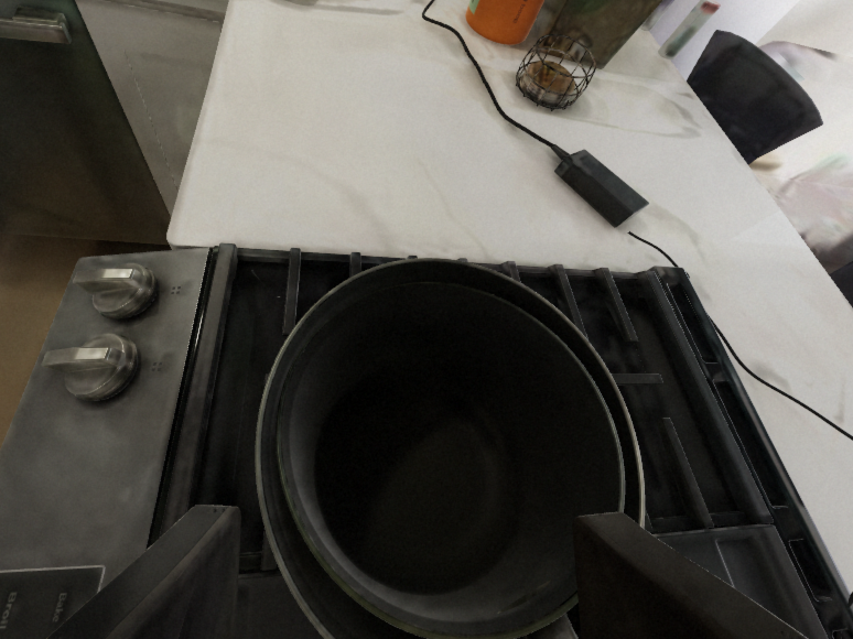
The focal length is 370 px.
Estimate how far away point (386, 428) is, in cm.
28.8
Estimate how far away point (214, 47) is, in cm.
69.1
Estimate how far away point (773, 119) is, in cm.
78.5
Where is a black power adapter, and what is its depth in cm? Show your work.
Location: (578, 173)
Opposite edges: (553, 145), (633, 216)
Apparent size = sqrt((633 - 553)**2 + (216 - 145)**2) = 107 px
Actual size ~ 15.4 cm
Distance = focal length * actual size / apparent size = 370 * 15.4 / 107 = 53.3 cm
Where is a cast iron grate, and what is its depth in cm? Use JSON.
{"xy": [701, 401], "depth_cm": 37.2}
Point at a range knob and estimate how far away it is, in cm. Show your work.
Location: (127, 279)
Opposite edges: (112, 267), (120, 318)
Apparent size = sqrt((120 - 112)**2 + (318 - 267)**2) = 52 px
Actual size ~ 4.6 cm
Distance = focal length * actual size / apparent size = 370 * 4.6 / 52 = 32.7 cm
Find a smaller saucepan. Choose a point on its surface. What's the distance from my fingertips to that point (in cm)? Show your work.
Where the fingertips would meet: at (406, 559), depth ~ 6.3 cm
Smaller saucepan: at (411, 461), depth ~ 27.5 cm
Ahead = object depth - fingertip depth = 27.5 - 6.3 = 21.2 cm
Right of the fingertips ~ 1.8 cm
Down from the fingertips ~ 8.3 cm
Straight-line distance = sqrt(ahead**2 + right**2 + down**2) = sqrt(21.2**2 + 1.8**2 + 8.3**2) = 22.8 cm
